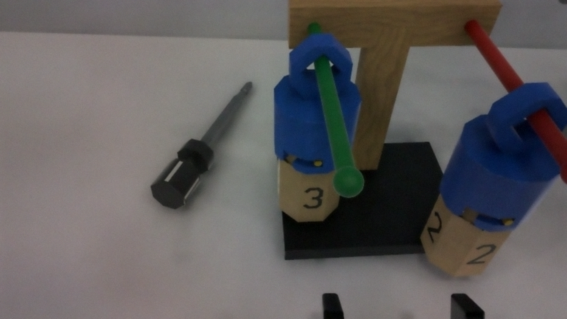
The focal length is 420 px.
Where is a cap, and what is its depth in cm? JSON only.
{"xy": [517, 162], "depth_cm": 20.1}
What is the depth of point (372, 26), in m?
0.240
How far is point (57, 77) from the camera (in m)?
0.428
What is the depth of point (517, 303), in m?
0.270
